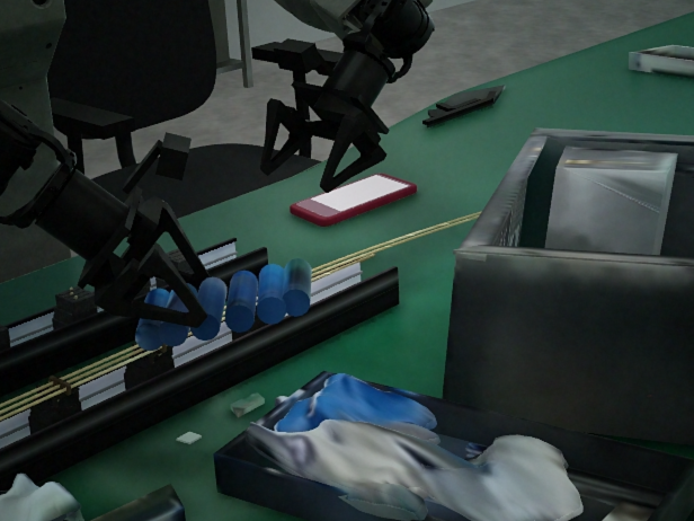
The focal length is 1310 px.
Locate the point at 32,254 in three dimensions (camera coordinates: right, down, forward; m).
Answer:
(-0.392, -0.008, 1.633)

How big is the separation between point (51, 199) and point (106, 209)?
1.81 inches

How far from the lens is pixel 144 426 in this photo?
1.173 meters

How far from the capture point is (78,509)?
994mm

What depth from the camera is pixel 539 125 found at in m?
2.024

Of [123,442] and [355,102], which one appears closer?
[123,442]

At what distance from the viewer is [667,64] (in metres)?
2.266

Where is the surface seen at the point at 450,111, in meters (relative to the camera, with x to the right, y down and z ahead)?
(0.164, -0.237, 2.083)

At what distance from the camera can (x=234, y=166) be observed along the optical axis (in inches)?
109.91

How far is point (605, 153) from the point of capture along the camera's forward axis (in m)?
1.355

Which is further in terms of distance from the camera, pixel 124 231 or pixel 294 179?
pixel 294 179

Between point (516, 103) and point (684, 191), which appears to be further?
point (516, 103)

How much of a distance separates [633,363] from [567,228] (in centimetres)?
28.1

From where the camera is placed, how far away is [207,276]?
116.8cm

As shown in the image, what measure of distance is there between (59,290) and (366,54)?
17.37 inches

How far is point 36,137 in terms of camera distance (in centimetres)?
105.3

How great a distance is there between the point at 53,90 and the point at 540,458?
6.114ft

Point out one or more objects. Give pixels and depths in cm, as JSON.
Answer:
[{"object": "smartphone", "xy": [392, 188], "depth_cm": 173.8}, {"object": "shallow rectangular tray", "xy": [658, 63], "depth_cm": 227.8}, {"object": "blue battery pack", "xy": [290, 288], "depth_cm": 110.3}, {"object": "white glove", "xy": [380, 475], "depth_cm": 100.4}]
